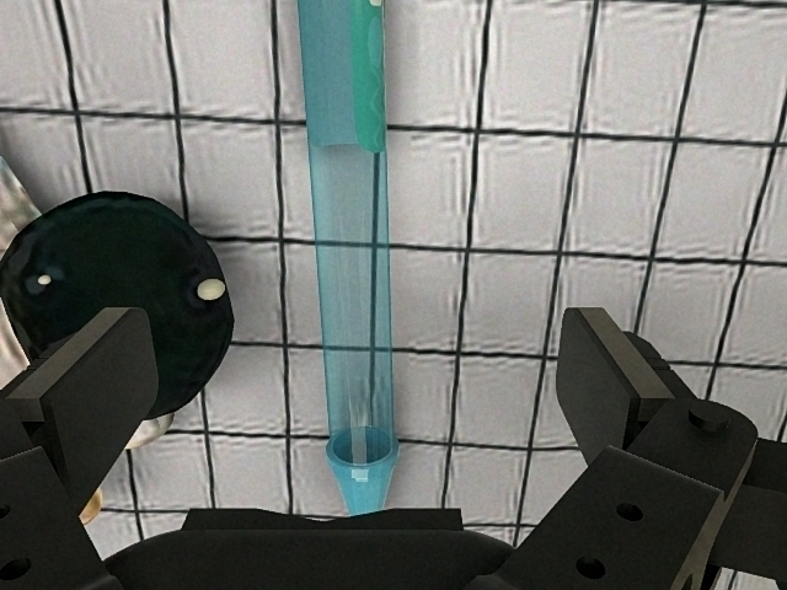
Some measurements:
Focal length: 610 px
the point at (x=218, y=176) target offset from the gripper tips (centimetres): 6 left, then 1 up, then 12 forward
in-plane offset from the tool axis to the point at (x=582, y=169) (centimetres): 8 right, then 1 up
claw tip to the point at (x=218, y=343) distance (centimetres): 11
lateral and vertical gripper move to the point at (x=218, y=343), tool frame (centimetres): 6 left, then 4 down
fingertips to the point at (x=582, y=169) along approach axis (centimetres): 12
